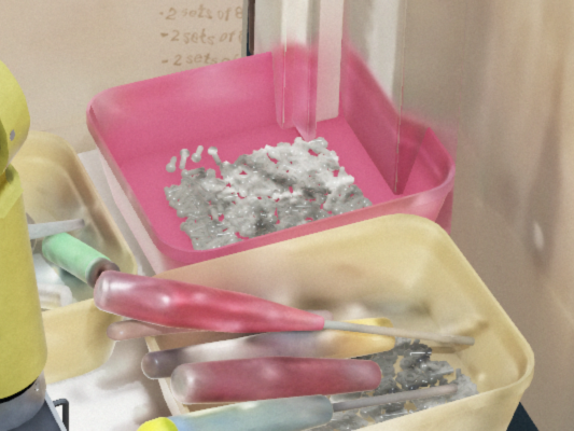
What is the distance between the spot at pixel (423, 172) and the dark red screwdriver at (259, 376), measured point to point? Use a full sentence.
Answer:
The distance of the spot at pixel (423, 172) from the dark red screwdriver at (259, 376) is about 0.24 m.
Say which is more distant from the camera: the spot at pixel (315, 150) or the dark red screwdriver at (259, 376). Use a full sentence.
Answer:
Between the dark red screwdriver at (259, 376) and the spot at pixel (315, 150), the one that lies farther from the camera is the spot at pixel (315, 150).
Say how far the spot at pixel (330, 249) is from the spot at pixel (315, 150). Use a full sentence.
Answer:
Going straight from the spot at pixel (330, 249) to the spot at pixel (315, 150) covers 0.14 m.
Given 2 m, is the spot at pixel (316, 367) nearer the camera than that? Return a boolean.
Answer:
True
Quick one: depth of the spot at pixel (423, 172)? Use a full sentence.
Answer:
The depth at the spot at pixel (423, 172) is 1.56 m.
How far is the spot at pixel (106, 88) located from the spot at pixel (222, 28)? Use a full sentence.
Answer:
A string stretched from the spot at pixel (106, 88) to the spot at pixel (222, 28) would measure 0.08 m.
